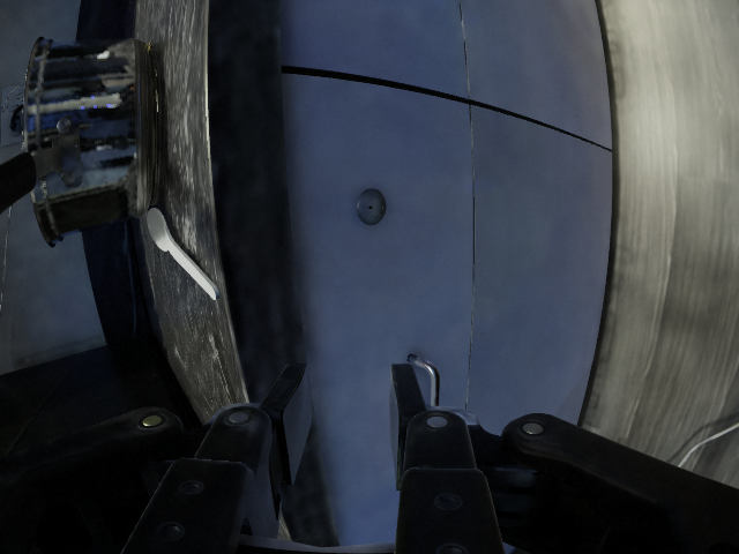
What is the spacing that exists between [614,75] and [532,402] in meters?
0.745

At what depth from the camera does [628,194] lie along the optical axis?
0.683 metres

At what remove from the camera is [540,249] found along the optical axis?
15.72 inches

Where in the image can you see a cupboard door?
[525,238]

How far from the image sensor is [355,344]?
228 mm

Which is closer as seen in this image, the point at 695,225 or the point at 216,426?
the point at 216,426

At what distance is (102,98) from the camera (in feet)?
0.562

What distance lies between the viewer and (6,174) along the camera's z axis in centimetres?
10.8

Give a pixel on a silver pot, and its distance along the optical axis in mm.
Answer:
(75,85), 157 mm

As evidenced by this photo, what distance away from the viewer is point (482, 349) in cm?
33.9

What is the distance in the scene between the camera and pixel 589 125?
49.4 centimetres

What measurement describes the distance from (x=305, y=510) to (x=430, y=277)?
0.626 ft

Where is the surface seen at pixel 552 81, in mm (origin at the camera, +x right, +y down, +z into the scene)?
(231, -247, 375)

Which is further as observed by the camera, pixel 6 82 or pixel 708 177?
pixel 708 177

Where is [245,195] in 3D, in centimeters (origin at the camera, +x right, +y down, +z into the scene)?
(-5.6, -3.7, 15.6)

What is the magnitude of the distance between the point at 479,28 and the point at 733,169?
0.700 metres

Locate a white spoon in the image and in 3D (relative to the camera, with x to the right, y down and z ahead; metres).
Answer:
(157, 230), at (-0.167, -0.037, 0.253)

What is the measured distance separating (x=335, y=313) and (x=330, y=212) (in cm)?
5.9

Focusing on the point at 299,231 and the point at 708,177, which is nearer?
the point at 299,231

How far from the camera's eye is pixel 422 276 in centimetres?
26.0
